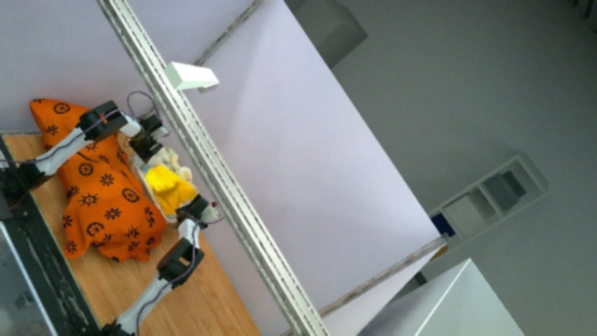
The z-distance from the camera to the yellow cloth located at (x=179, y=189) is 7.1 feet.
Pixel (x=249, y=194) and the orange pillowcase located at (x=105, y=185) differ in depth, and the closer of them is the orange pillowcase located at (x=105, y=185).
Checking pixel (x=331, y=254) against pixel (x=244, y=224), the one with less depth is pixel (x=244, y=224).
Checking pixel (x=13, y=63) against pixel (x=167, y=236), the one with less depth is pixel (x=13, y=63).
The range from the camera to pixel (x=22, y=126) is 6.5 feet.
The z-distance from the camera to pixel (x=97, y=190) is 6.0 feet.
